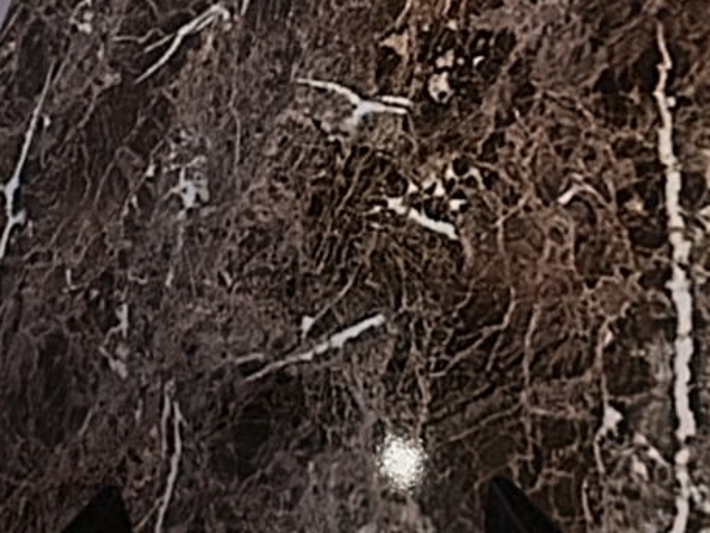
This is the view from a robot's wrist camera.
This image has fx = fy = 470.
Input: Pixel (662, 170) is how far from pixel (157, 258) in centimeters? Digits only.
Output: 26.9
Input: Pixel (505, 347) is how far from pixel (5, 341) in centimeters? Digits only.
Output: 32.5
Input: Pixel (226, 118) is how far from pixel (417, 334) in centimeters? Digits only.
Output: 17.0
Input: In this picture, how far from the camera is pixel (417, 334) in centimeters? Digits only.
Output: 24.1
